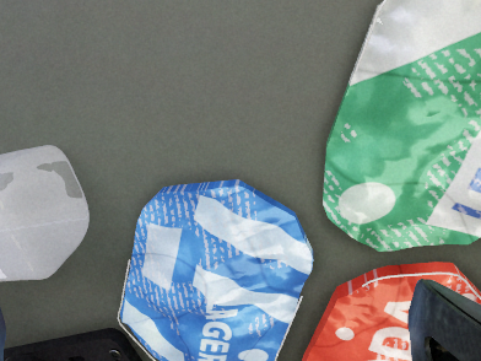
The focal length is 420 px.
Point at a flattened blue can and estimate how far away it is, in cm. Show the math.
Position in the image: (242, 289)
Endpoints: (132, 251), (297, 307)
Span in pixels = sqrt((297 - 132)^2 + (307 - 251)^2) = 174 px
True span: about 10.7 cm
Depth = focal length * true span / span in pixels = 420 * 10.7 / 174 = 25.8 cm
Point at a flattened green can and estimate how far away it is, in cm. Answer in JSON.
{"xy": [431, 145], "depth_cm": 18.6}
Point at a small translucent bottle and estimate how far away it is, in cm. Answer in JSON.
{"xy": [28, 204], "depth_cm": 21.1}
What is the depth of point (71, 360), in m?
0.325
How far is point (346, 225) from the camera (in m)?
0.216
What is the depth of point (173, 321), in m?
0.277
